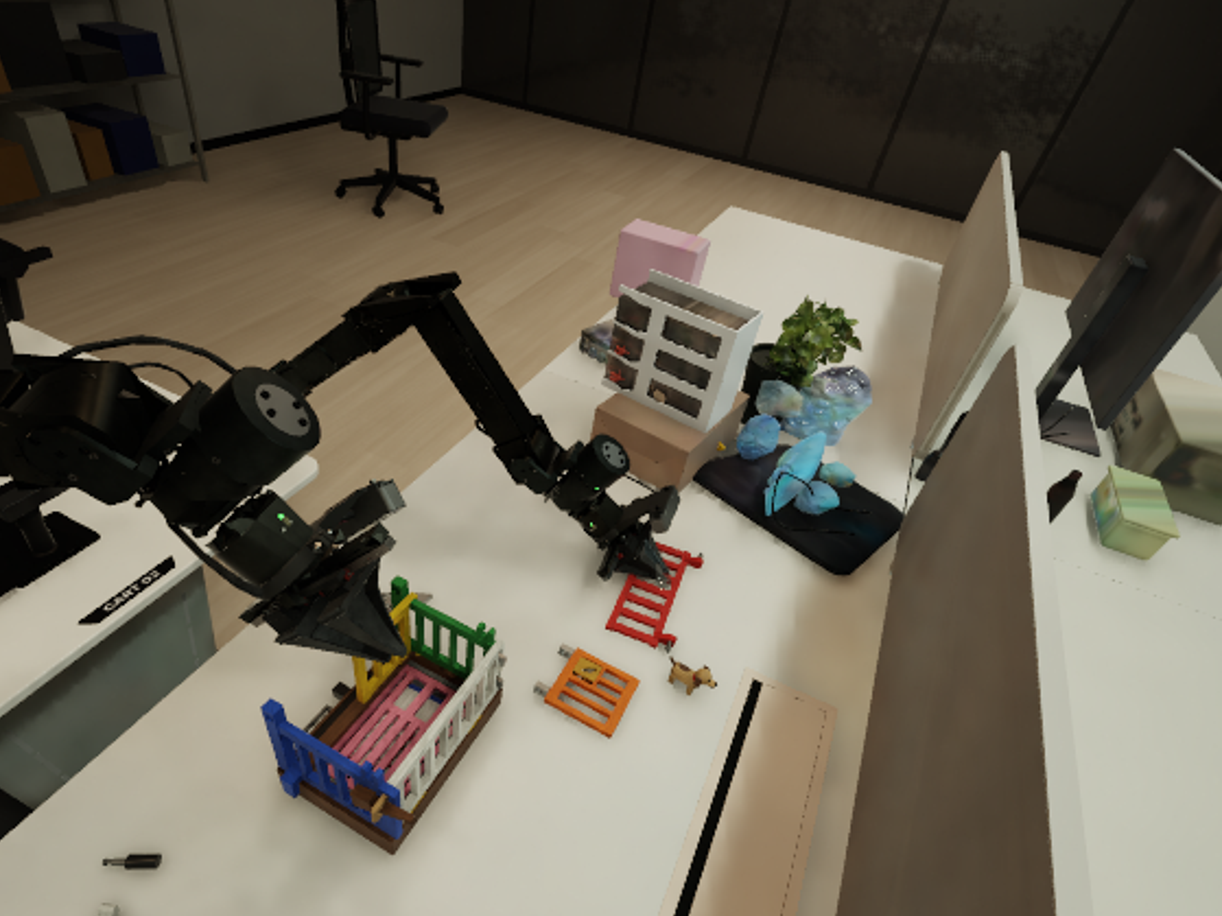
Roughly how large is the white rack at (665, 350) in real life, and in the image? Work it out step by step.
True span ≈ 21.8 cm
Edge pixels: (614, 327), (743, 375)
Span in pixels = √((743 − 614)² + (375 − 327)²) = 138 px
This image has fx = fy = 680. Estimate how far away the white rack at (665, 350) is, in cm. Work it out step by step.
Distance = focal length × true span ÷ span in pixels = 680 × 21.8 ÷ 138 = 107.4 cm
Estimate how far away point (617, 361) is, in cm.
111.1
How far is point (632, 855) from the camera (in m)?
0.67
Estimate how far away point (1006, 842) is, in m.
0.40
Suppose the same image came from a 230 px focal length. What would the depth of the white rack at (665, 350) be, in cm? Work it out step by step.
Distance = focal length × true span ÷ span in pixels = 230 × 21.8 ÷ 138 = 36.3 cm
